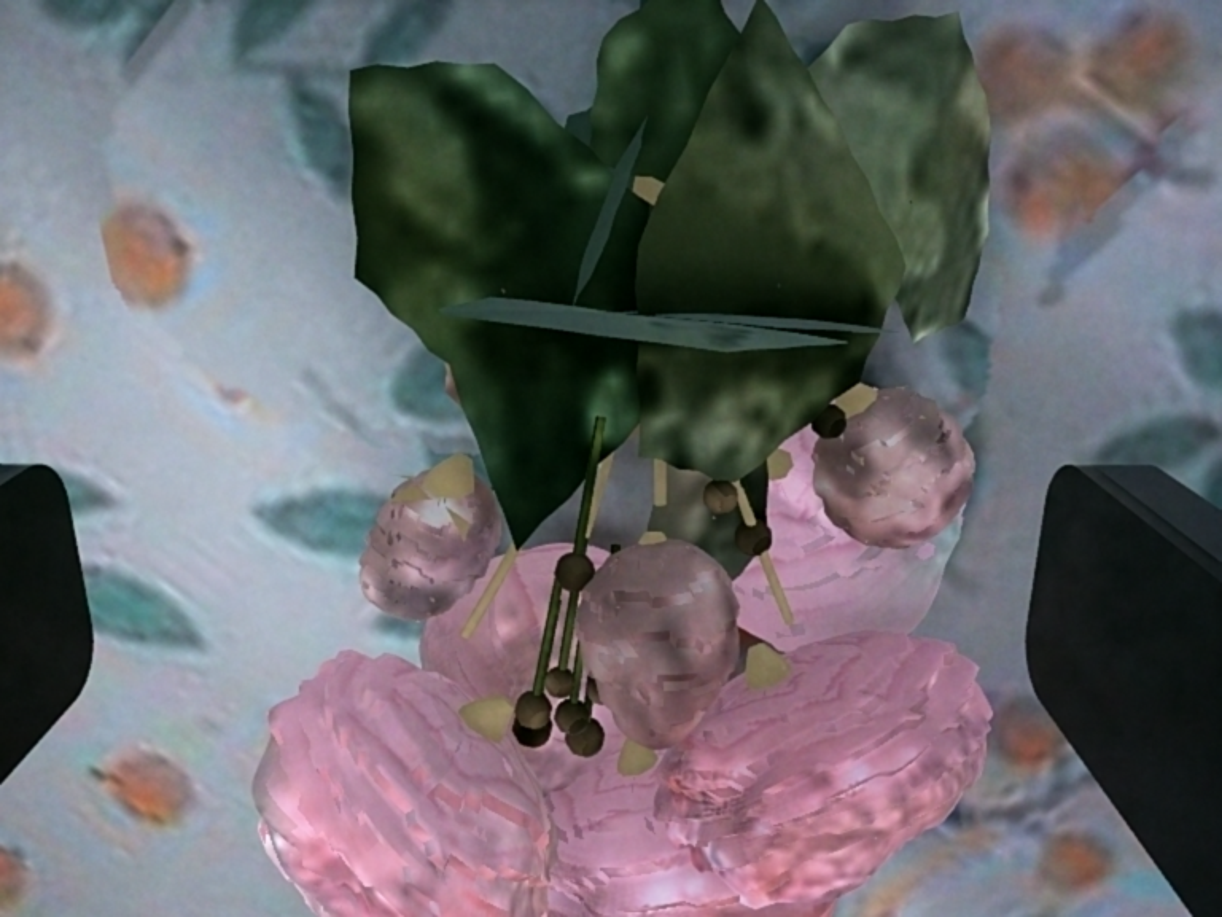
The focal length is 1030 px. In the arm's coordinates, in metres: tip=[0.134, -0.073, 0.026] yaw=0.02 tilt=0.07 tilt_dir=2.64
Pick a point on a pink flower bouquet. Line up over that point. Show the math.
Pink flower bouquet: pixel (525, 725)
Going straight down, the gripper lands at: (611, 372)
Offset right in the image ≈ -0.015 m
Offset up in the image ≈ -0.064 m
Image right, in the arm's axes = (cos(yaw), sin(yaw)) = (cos(0.02), sin(0.02)) = (1.000, 0.020)
Image up, in the arm's axes = (-sin(yaw), cos(yaw)) = (-0.020, 1.000)
Move = offset right × image right + offset up × image up = -0.015 × (1.000, 0.020) + (-0.064) × (-0.020, 1.000) = (-0.014, -0.064) m
Goal = tip + move = (0.134, -0.073) + (-0.014, -0.064) = (0.120, -0.137) m
Length of the move = √((-0.014)² + (-0.064)²) = 0.066 m
Already lined up (within 0.02 m)? 0.066 ≥ 0.02, so no
